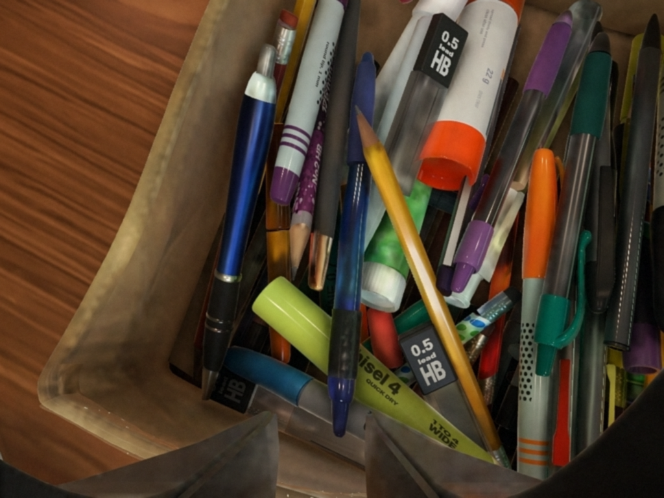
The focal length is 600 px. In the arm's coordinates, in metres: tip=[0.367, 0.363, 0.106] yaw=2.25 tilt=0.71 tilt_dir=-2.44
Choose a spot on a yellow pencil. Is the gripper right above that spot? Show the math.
Yellow pencil: pixel (441, 324)
Spot straight below the gripper: (331, 385)
Gap right in the image ≈ 0.040 m
Gap up in the image ≈ 0.021 m
Image right, in the arm's axes = (cos(yaw), sin(yaw)) = (cos(2.25), sin(2.25)) = (-0.628, 0.778)
Image up, in the arm's axes = (-sin(yaw), cos(yaw)) = (-0.778, -0.628)
Move = gap right · image right + gap up · image up = 0.040 · (-0.628, 0.778) + 0.021 · (-0.778, -0.628) = (-0.041, 0.018) m
Goal = tip + move = (0.367, 0.363) + (-0.041, 0.018) = (0.326, 0.381) m
Distance to move = √((-0.041)² + 0.018²) = 0.045 m
Lined up (within 0.02 m)? 0.045 ≥ 0.02, so no
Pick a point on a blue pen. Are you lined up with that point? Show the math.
Blue pen: pixel (348, 300)
Spot straight below the gripper: (331, 385)
Gap right in the image ≈ 0.005 m
Gap up in the image ≈ 0.029 m
Image right, in the arm's axes = (cos(yaw), sin(yaw)) = (cos(2.25), sin(2.25)) = (-0.628, 0.778)
Image up, in the arm's axes = (-sin(yaw), cos(yaw)) = (-0.778, -0.628)
Move = gap right · image right + gap up · image up = 0.005 · (-0.628, 0.778) + 0.029 · (-0.778, -0.628) = (-0.026, -0.014) m
Goal = tip + move = (0.367, 0.363) + (-0.026, -0.014) = (0.341, 0.349) m
Distance to move = √((-0.026)² + (-0.014)²) = 0.030 m
Lined up (within 0.02 m)? 0.030 ≥ 0.02, so no
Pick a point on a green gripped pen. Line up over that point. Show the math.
Green gripped pen: pixel (591, 83)
Spot straight below the gripper: (331, 385)
Gap right in the image ≈ 0.098 m
Gap up in the image ≈ 0.111 m
Image right, in the arm's axes = (cos(yaw), sin(yaw)) = (cos(2.25), sin(2.25)) = (-0.628, 0.778)
Image up, in the arm's axes = (-sin(yaw), cos(yaw)) = (-0.778, -0.628)
Move = gap right · image right + gap up · image up = 0.098 · (-0.628, 0.778) + 0.111 · (-0.778, -0.628) = (-0.148, 0.007) m
Goal = tip + move = (0.367, 0.363) + (-0.148, 0.007) = (0.219, 0.370) m
Distance to move = √((-0.148)² + 0.007²) = 0.148 m
Lined up before the move (within 0.02 m)? 0.148 ≥ 0.02, so no
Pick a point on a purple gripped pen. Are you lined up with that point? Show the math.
Purple gripped pen: pixel (513, 143)
Spot straight below the gripper: (331, 385)
Gap right in the image ≈ 0.070 m
Gap up in the image ≈ 0.090 m
Image right, in the arm's axes = (cos(yaw), sin(yaw)) = (cos(2.25), sin(2.25)) = (-0.628, 0.778)
Image up, in the arm's axes = (-sin(yaw), cos(yaw)) = (-0.778, -0.628)
Move = gap right · image right + gap up · image up = 0.070 · (-0.628, 0.778) + 0.090 · (-0.778, -0.628) = (-0.114, -0.002) m
Goal = tip + move = (0.367, 0.363) + (-0.114, -0.002) = (0.253, 0.361) m
Distance to move = √((-0.114)² + (-0.002)²) = 0.114 m
Lined up (within 0.02 m)? 0.114 ≥ 0.02, so no
